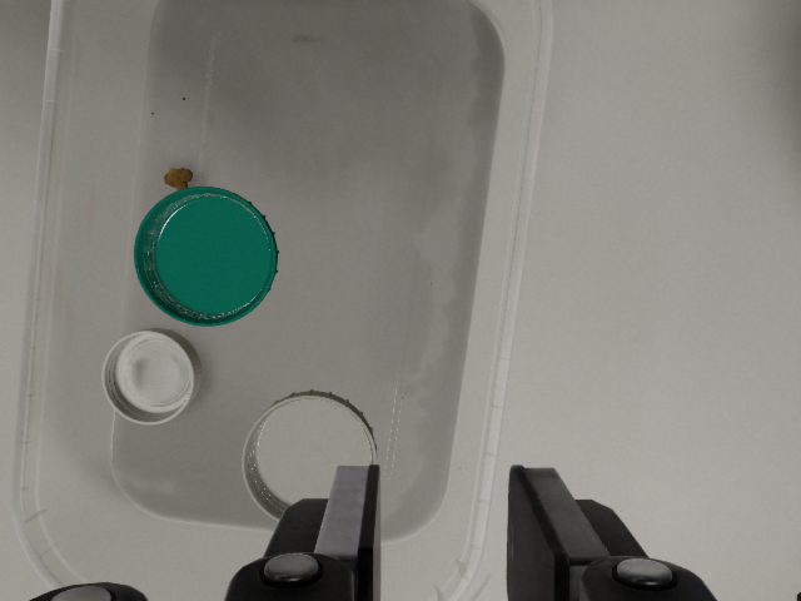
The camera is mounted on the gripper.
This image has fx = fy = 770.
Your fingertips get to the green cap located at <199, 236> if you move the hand 7 centimetres to the left, 5 centimetres up and 12 centimetres forward.
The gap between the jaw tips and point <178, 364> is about 14 centimetres.
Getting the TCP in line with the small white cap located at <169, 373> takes 8 centimetres to the left and 0 centimetres up.
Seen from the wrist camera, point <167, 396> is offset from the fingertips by 8 centimetres to the left.
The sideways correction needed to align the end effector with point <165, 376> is 8 centimetres to the left.
